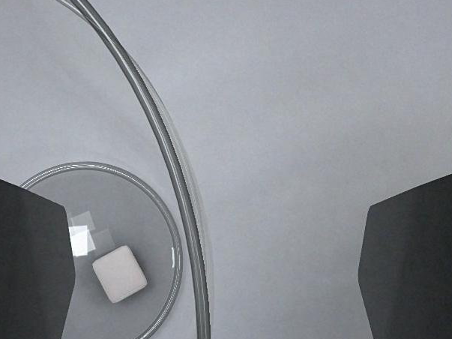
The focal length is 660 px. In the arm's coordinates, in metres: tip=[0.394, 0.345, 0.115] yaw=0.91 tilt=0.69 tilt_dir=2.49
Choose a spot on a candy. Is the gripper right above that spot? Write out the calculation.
Candy: pixel (119, 268)
Where the gripper would land: (219, 242)
Error right in the picture: about -0.031 m
Error up in the picture: about -0.008 m
Picture right, in the arm's axes = (cos(yaw), sin(yaw)) = (cos(0.91), sin(0.91)) = (0.614, 0.790)
Picture up, in the arm's axes = (-sin(yaw), cos(yaw)) = (-0.790, 0.614)
Move = error right * picture right + error up * picture up = -0.031 * (0.614, 0.790) + (-0.008) * (-0.790, 0.614) = (-0.013, -0.029) m
Goal = tip + move = (0.394, 0.345) + (-0.013, -0.029) = (0.381, 0.316) m
Distance to move = sqrt((-0.013)^2 + (-0.029)^2) = 0.032 m
Lined up (within 0.02 m)? 0.032 >= 0.02, so no
